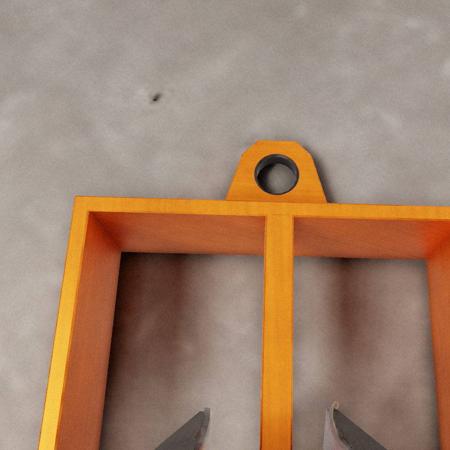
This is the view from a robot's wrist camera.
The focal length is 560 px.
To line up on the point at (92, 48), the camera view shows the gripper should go up.
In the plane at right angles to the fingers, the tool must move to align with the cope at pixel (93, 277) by 4.4cm left and 3.0cm up.
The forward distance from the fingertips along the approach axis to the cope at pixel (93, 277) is 2.3cm.
